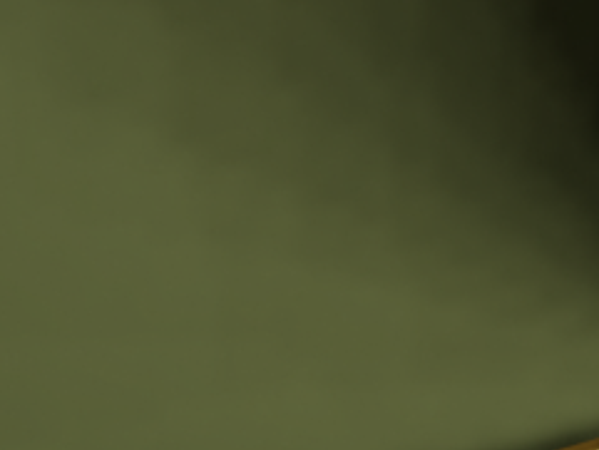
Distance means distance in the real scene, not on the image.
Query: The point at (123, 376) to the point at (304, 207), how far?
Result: Between the point at (123, 376) and the point at (304, 207), the distance is 0.42 metres.
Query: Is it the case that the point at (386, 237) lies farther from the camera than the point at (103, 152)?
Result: Yep
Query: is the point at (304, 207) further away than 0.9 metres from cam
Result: Yep
